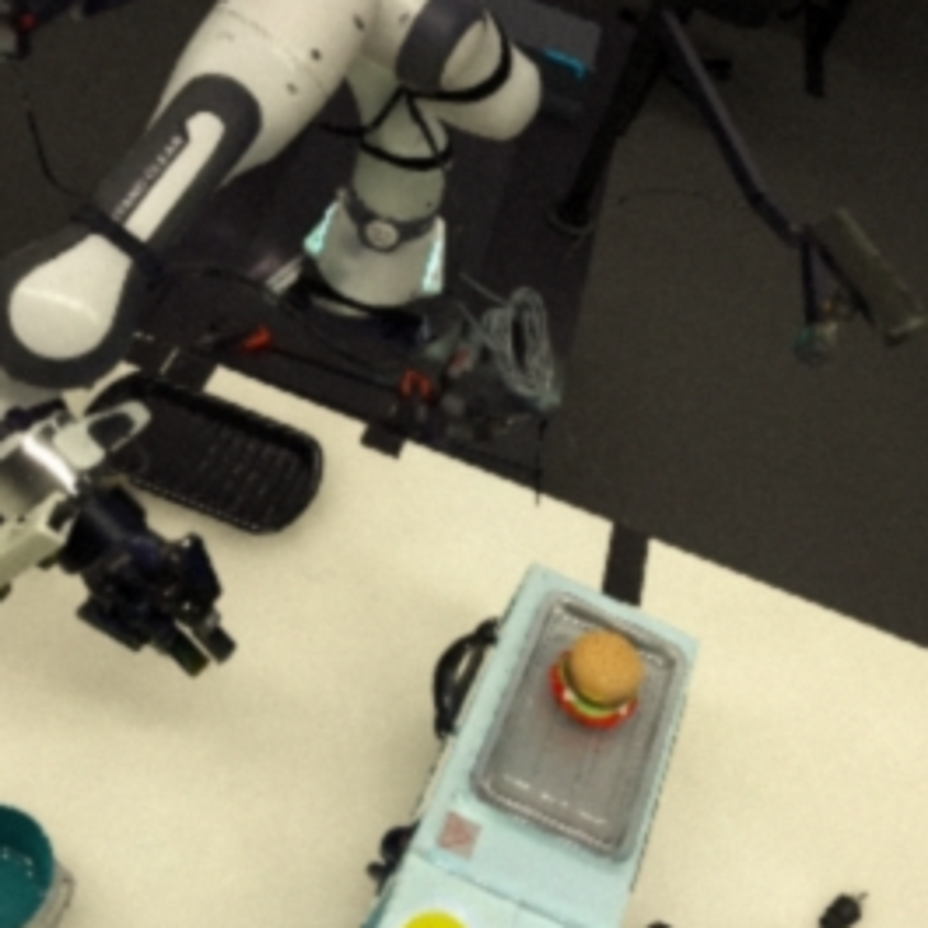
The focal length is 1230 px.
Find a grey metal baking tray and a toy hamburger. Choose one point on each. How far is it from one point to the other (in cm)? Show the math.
Grey metal baking tray: at (590, 772), depth: about 106.3 cm
Toy hamburger: at (604, 691), depth: about 105.0 cm
Offset across the image: about 7.3 cm
Depth offset = 106.3 - 105.0 = 1.3 cm
Straight-line distance = sqrt(offset across the image^2 + depth offset^2) = sqrt(7.3^2 + 1.3^2) = 7.4 cm
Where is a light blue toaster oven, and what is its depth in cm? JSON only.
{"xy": [481, 901], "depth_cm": 94.4}
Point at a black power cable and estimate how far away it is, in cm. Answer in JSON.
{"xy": [849, 915], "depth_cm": 126.0}
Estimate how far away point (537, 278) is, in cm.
183.6
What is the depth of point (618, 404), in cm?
279.0
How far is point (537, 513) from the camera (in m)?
1.487
